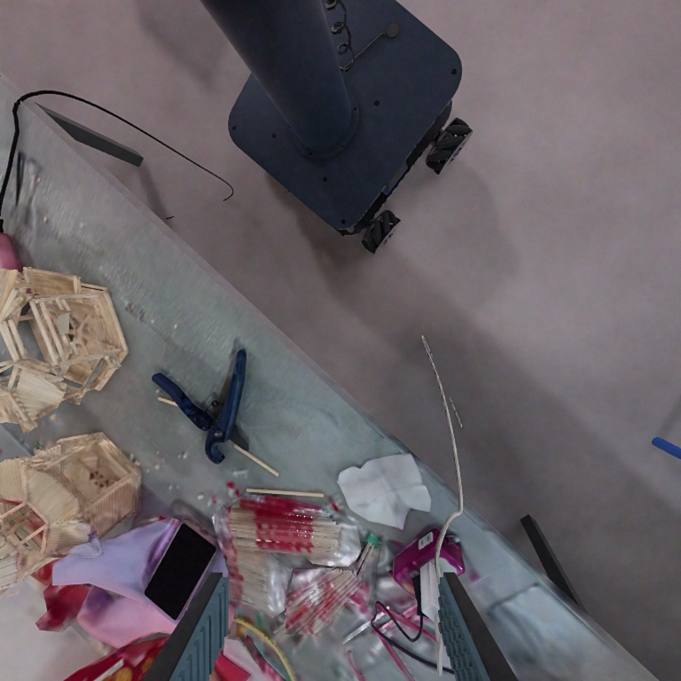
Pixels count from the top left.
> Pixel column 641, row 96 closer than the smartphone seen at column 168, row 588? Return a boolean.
False
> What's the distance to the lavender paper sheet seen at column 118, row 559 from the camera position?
Approx. 0.486m
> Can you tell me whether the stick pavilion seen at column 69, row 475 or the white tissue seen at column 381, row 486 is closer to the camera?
The white tissue
